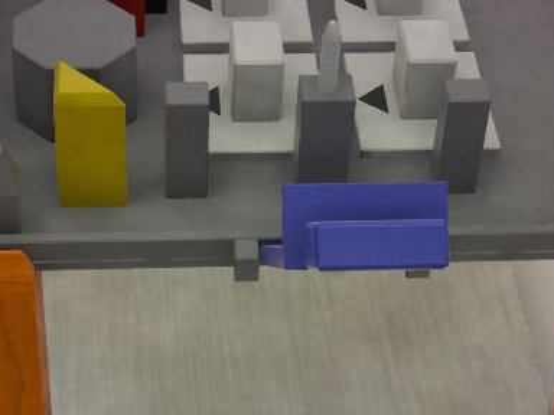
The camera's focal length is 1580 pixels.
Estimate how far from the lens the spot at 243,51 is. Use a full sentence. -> The spot at 243,51 has a depth from the camera of 30.8 cm.
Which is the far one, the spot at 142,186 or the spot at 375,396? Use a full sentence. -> When the spot at 142,186 and the spot at 375,396 are compared by camera distance, the farther is the spot at 375,396.
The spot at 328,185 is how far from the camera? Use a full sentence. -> The spot at 328,185 is at a depth of 24.6 cm.
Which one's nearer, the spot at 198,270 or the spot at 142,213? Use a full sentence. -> Looking at the spot at 198,270 and the spot at 142,213, what sits nearer the lens is the spot at 142,213.
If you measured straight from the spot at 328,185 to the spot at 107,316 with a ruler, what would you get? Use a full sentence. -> The spot at 328,185 and the spot at 107,316 sit about 21.3 cm from each other.
